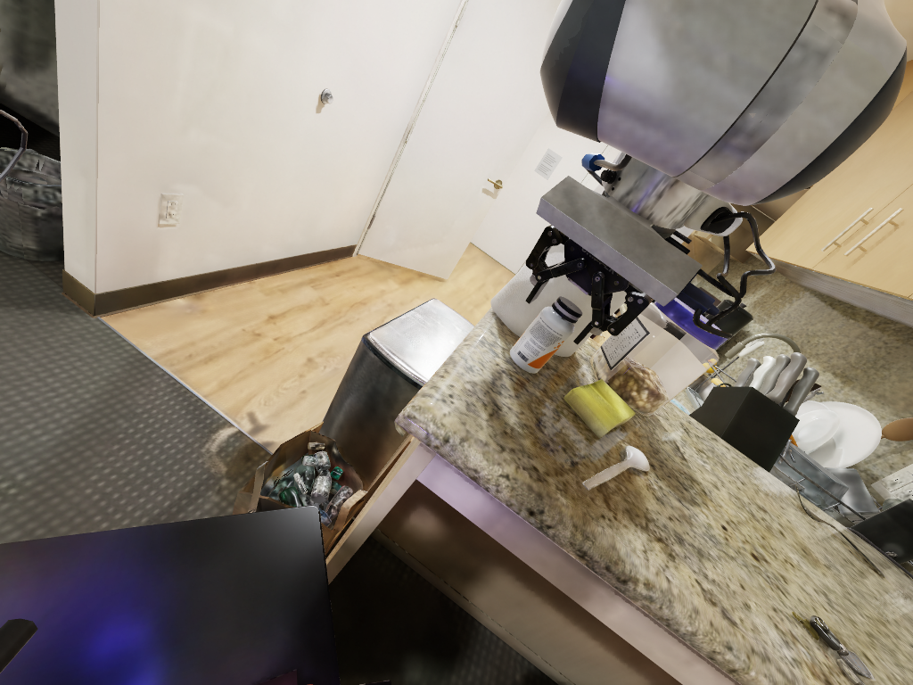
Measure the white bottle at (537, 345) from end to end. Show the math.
True size ~ 9.9 cm
Edges: (520, 367), (566, 310)
Apparent size = sqrt((566 - 520)**2 + (367 - 310)**2) = 73 px
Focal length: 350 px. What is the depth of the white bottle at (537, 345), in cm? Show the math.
Depth = focal length * true size / apparent size = 350 * 9.9 / 73 = 47.5 cm
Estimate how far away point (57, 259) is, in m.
1.314
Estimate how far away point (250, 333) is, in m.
1.553
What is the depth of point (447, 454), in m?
0.320
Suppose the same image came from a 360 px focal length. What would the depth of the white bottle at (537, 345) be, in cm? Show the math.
Depth = focal length * true size / apparent size = 360 * 9.9 / 73 = 48.8 cm
